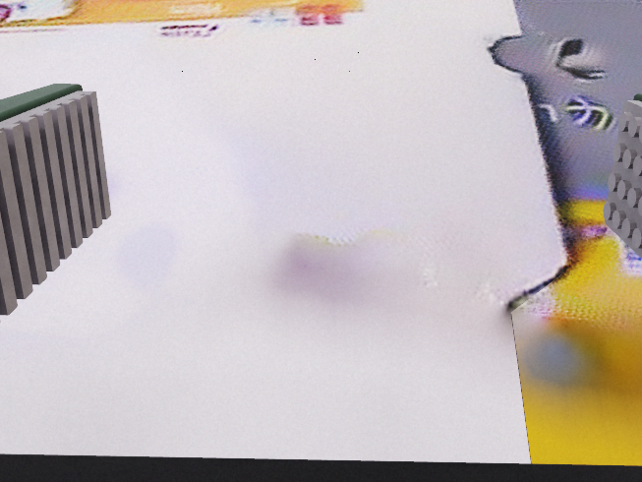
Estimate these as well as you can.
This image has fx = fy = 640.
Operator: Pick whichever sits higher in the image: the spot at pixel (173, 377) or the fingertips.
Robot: In the image, the fingertips appear higher than the spot at pixel (173, 377).
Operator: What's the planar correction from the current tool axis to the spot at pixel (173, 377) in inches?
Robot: The offset is 2.6in to the left and 4.2in down.
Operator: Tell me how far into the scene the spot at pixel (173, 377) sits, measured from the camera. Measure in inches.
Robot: I'd estimate 9.2in.
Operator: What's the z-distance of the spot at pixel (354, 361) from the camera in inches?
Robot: 9.2in, roughly.
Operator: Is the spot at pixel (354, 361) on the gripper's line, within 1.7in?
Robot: No
